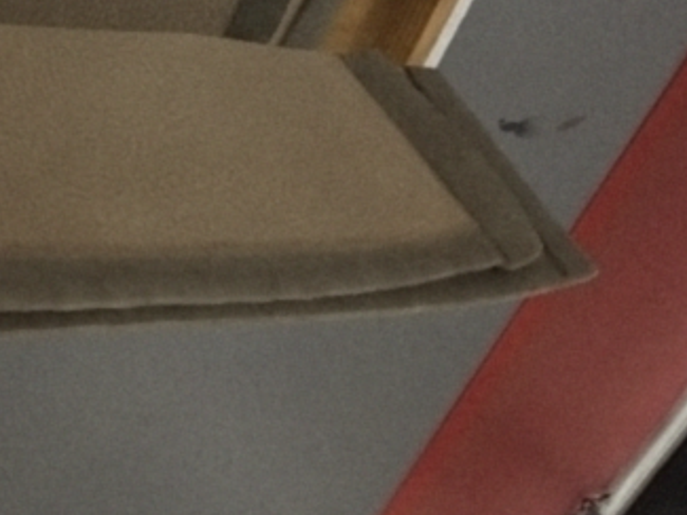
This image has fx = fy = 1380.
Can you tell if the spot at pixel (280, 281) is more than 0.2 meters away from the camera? yes
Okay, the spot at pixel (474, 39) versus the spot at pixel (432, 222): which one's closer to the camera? the spot at pixel (432, 222)
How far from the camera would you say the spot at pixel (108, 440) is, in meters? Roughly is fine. about 2.0 meters
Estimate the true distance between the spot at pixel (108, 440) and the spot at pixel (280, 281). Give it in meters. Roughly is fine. about 1.8 meters
